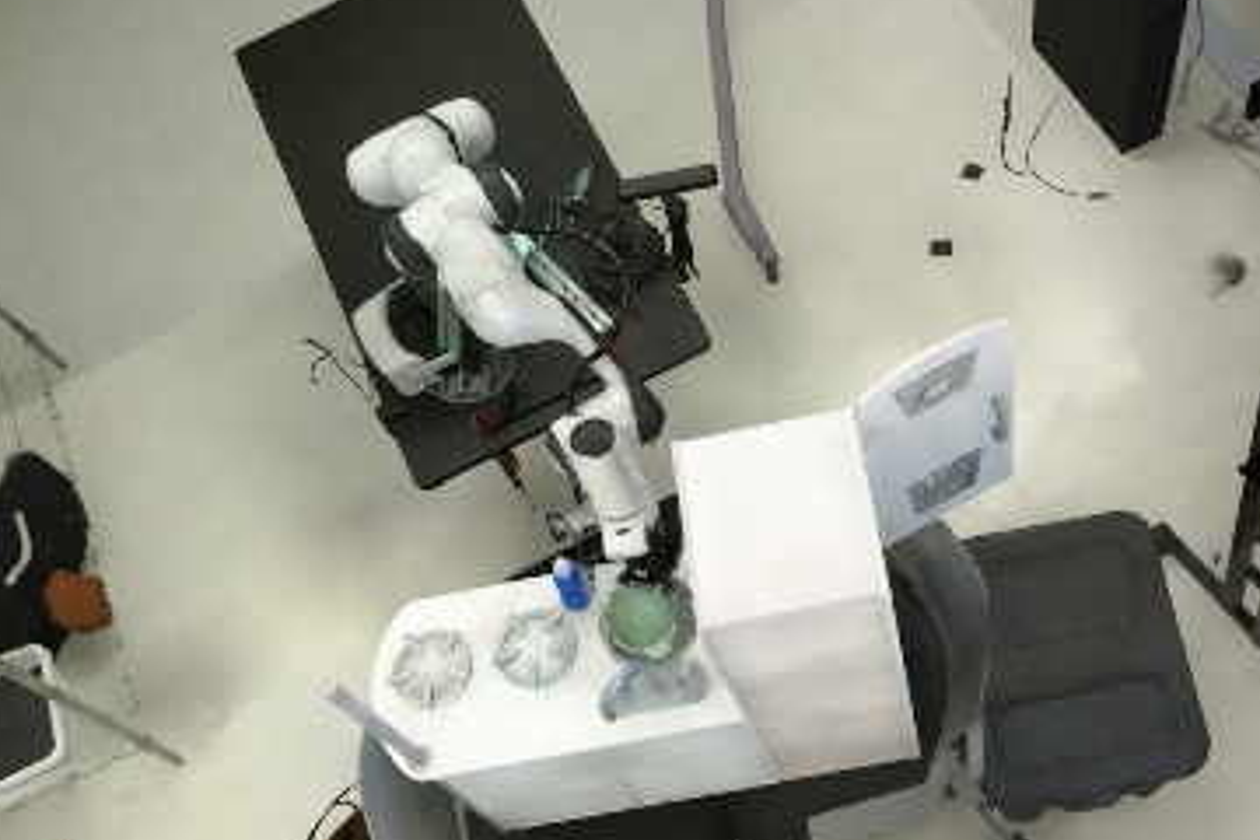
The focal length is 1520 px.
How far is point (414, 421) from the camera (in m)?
2.81
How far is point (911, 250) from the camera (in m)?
3.68
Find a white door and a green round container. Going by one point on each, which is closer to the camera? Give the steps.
White door: pixel (939, 414), depth ≈ 220.5 cm
Green round container: pixel (631, 607), depth ≈ 244.4 cm
Comparison: 220.5 < 244.4
Closer to the camera: white door
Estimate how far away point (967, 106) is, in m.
3.82
